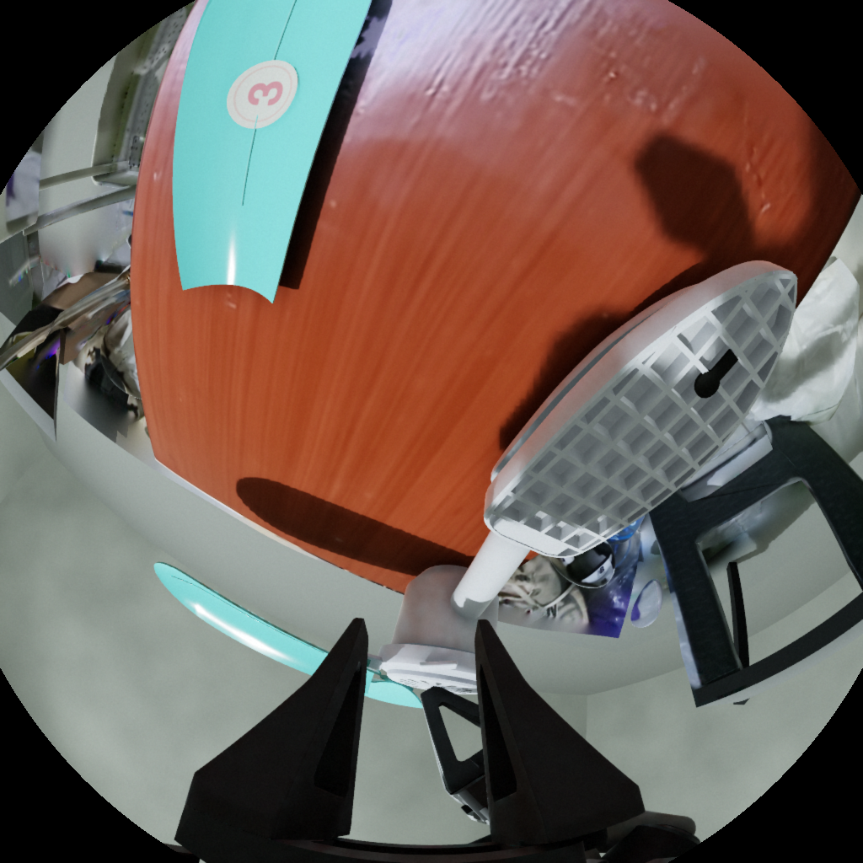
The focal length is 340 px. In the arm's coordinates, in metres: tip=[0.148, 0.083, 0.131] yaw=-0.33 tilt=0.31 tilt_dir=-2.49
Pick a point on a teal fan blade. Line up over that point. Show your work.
Teal fan blade: pixel (241, 99)
Where the gripper would land: (457, 450)
Error right in the picture ≈ -0.091 m
Error up in the picture ≈ 0.176 m
Picture right, in the arm's axes = (cos(yaw), sin(yaw)) = (cos(-0.33), sin(-0.33)) = (0.946, -0.324)
Picture up, in the arm's axes = (-sin(yaw), cos(yaw)) = (0.324, 0.946)
Move = error right · picture right + error up · picture up = -0.091 · (0.946, -0.324) + 0.176 · (0.324, 0.946) = (-0.029, 0.196) m
New position = tip + move = (0.148, 0.083) + (-0.029, 0.196) = (0.119, 0.279) m
Length of the move = √((-0.029)² + 0.196²) = 0.198 m
Lined up before moving (within 0.02 m)? 0.198 ≥ 0.02, so no
